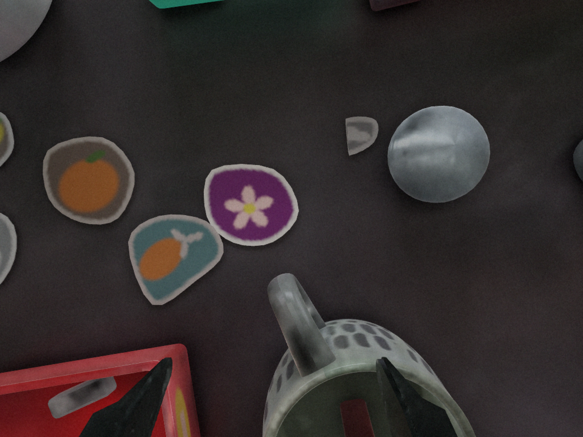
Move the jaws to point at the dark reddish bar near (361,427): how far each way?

46 mm to the right; 83 mm down

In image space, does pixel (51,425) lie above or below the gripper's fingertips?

below

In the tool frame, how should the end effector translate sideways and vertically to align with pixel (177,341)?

69 mm to the left; 59 mm down

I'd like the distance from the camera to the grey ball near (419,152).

210 mm

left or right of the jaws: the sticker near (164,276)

left

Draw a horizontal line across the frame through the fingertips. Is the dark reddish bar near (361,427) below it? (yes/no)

yes

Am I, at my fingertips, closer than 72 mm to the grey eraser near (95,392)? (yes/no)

no

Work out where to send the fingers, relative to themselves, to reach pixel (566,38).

190 mm to the right; 133 mm up; 153 mm forward

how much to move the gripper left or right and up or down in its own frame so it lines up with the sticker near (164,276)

78 mm to the left; 18 mm down

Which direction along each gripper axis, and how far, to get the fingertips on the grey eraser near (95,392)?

117 mm to the left; 81 mm down; 69 mm forward

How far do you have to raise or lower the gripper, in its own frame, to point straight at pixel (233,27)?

142 mm up

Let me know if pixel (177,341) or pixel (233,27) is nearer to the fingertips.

pixel (177,341)

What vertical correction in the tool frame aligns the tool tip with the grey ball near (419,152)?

68 mm up

